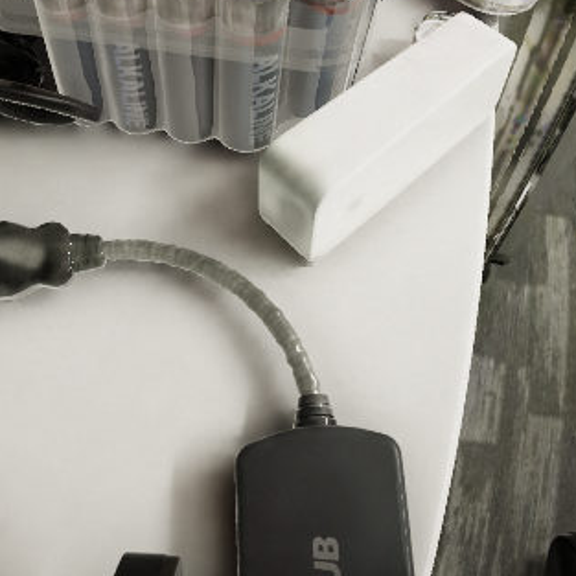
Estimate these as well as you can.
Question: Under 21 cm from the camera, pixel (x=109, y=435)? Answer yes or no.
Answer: Yes

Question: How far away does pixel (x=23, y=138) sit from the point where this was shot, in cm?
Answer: 15.0

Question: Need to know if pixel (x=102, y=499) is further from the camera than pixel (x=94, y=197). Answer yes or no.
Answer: No

